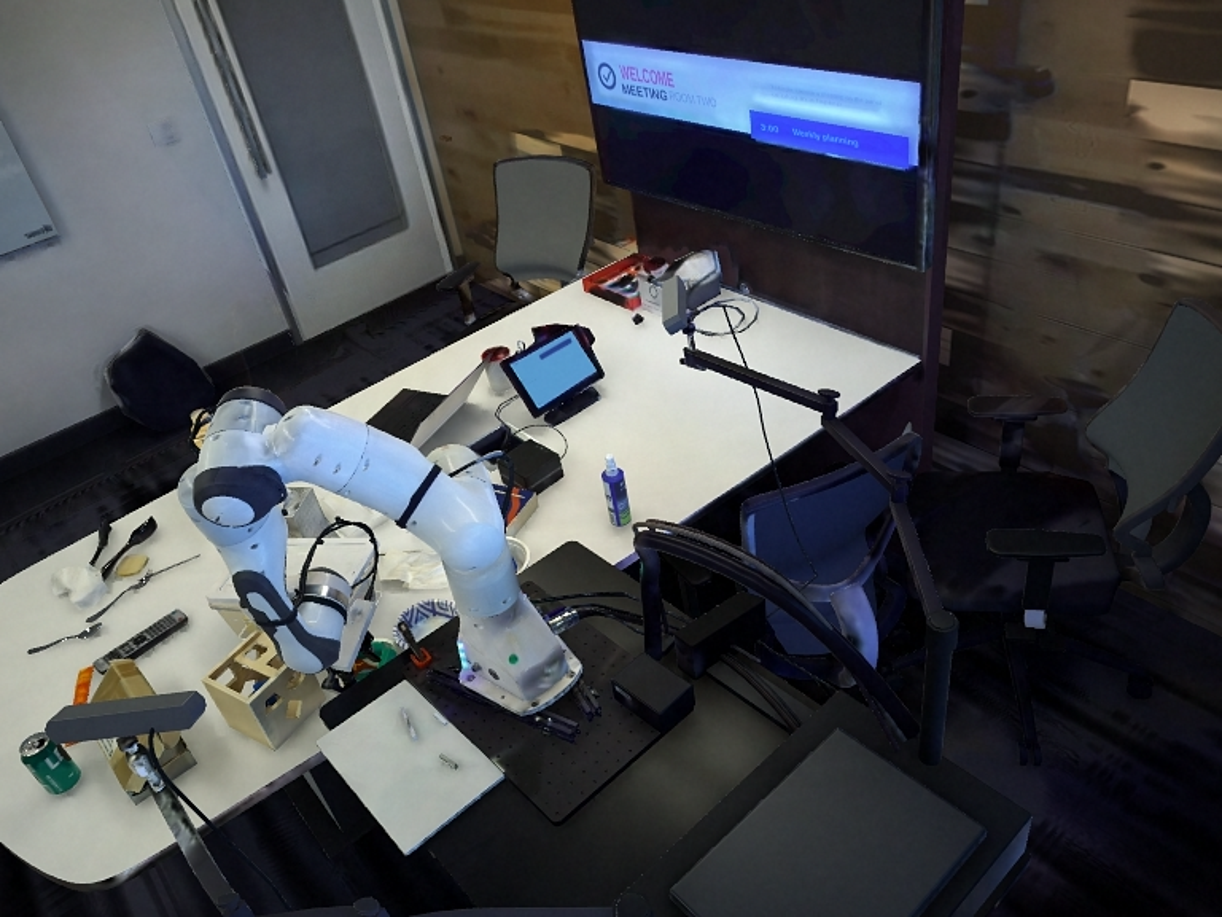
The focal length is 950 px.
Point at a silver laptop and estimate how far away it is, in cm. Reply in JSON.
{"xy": [396, 416], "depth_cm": 270.6}
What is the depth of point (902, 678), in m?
2.60
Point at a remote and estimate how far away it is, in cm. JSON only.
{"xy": [139, 643], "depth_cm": 208.0}
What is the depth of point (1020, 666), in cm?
247.5
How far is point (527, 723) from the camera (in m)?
1.58
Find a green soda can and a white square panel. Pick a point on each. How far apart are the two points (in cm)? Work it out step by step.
Green soda can: at (45, 763), depth ≈ 175.2 cm
White square panel: at (396, 766), depth ≈ 155.5 cm
Gap across the image ≈ 69.6 cm
Depth gap = 175.2 - 155.5 = 19.7 cm
Distance = √(gap across the image² + depth gap²) = √(69.6² + 19.7²) = 72.3 cm
